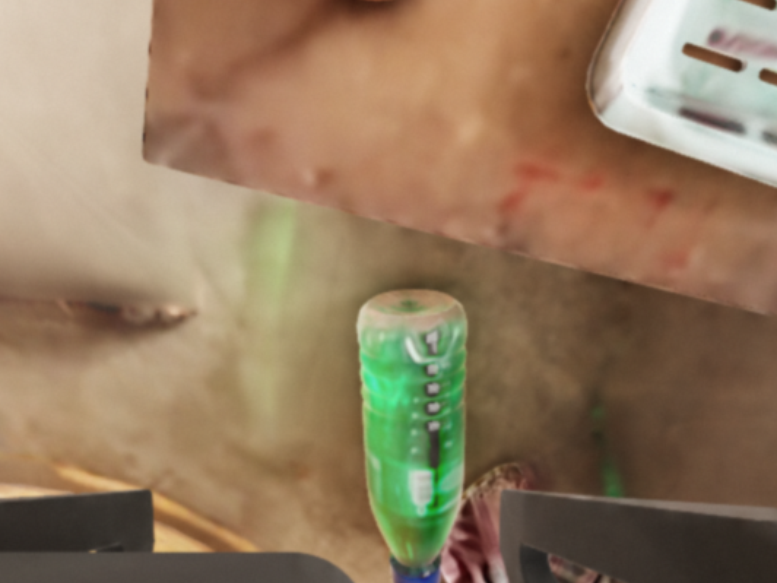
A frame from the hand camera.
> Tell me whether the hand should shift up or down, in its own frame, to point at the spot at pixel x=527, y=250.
Shift up.
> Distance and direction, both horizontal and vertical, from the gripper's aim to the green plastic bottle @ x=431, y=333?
Jog 39 millimetres right and 30 millimetres up.
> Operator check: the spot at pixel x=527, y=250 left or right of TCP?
Right!
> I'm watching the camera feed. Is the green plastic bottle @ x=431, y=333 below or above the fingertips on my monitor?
The green plastic bottle @ x=431, y=333 appears above the fingertips in the picture.
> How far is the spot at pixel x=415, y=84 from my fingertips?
I'd put it at 137 millimetres.
